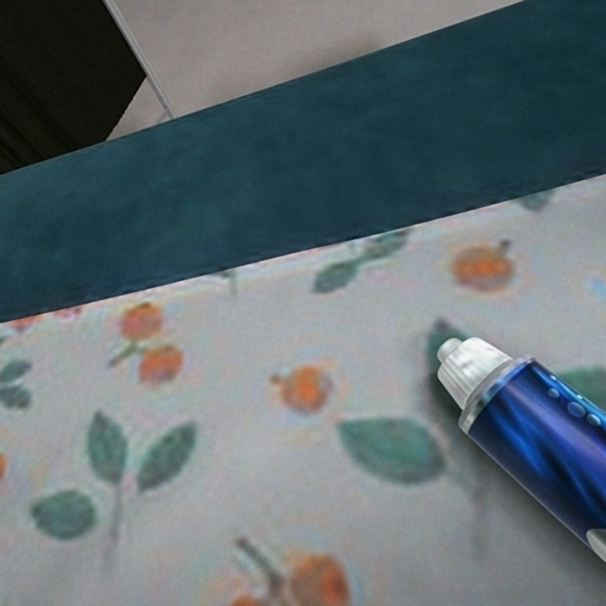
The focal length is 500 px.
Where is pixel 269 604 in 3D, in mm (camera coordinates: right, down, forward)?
(-13, 113, 187)

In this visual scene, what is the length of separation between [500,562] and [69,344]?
0.767ft

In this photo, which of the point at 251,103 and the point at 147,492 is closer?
the point at 147,492

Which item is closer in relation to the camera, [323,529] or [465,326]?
[323,529]

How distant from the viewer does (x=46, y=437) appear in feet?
0.819

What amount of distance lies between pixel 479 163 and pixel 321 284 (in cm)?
10.8

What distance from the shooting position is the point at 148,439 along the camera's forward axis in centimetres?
23.4

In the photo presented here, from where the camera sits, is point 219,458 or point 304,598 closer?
point 304,598

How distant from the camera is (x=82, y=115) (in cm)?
111.6

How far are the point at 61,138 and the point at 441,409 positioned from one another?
3.650 ft

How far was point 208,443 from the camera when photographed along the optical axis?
0.741 feet

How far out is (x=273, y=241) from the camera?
27.7 cm

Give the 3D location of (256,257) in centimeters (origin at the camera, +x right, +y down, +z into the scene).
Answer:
(-2.6, -2.5, 27.5)

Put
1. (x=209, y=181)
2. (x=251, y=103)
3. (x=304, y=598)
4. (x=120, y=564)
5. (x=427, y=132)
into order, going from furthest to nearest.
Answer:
(x=251, y=103) → (x=209, y=181) → (x=427, y=132) → (x=120, y=564) → (x=304, y=598)

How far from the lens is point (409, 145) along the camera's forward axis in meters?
0.287

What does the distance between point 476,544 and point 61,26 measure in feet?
4.024

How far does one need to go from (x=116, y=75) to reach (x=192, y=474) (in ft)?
4.008

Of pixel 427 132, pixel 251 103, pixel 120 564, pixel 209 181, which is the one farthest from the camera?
pixel 251 103

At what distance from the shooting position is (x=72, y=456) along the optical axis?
0.789 feet

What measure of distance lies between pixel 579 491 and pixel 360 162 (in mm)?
204

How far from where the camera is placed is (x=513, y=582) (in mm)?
171

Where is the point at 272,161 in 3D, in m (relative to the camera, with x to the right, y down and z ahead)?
(-0.019, -0.088, 0.310)

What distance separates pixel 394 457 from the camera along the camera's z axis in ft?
0.662
